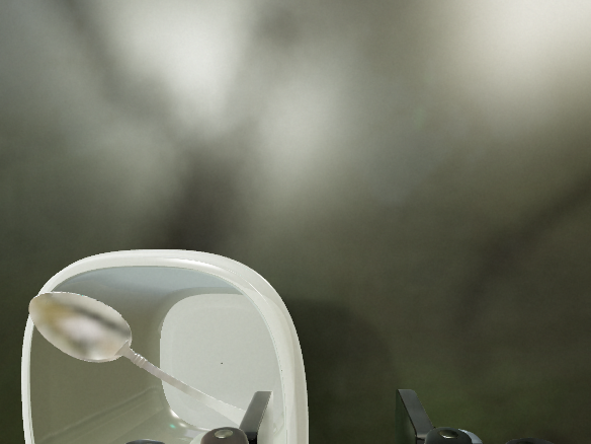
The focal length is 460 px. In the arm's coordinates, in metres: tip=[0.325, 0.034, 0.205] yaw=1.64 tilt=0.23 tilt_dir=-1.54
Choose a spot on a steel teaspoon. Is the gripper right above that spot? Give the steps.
Steel teaspoon: at (86, 325)
Going straight down, the gripper lands at: (377, 335)
Error right in the picture ~ -0.163 m
Error up in the picture ~ 0.012 m
Picture right, in the arm's axes = (cos(yaw), sin(yaw)) = (cos(1.64), sin(1.64)) = (-0.069, 0.998)
Picture up, in the arm's axes = (-sin(yaw), cos(yaw)) = (-0.998, -0.069)
Move = error right * picture right + error up * picture up = -0.163 * (-0.069, 0.998) + 0.012 * (-0.998, -0.069) = (-0.001, -0.164) m
Target = tip + move = (0.325, 0.034) + (-0.001, -0.164) = (0.324, -0.130) m
Distance to move = sqrt((-0.001)**2 + (-0.164)**2) = 0.164 m
Lined up (within 0.02 m)? 0.164 >= 0.02, so no
